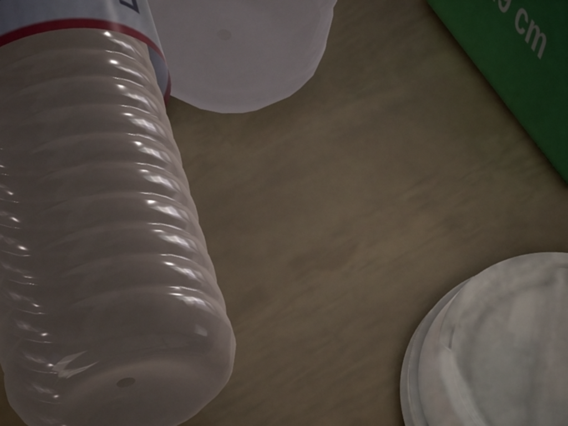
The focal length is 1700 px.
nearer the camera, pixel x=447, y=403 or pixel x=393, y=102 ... pixel x=447, y=403
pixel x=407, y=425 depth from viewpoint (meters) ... 0.461
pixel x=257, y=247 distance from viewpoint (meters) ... 0.492
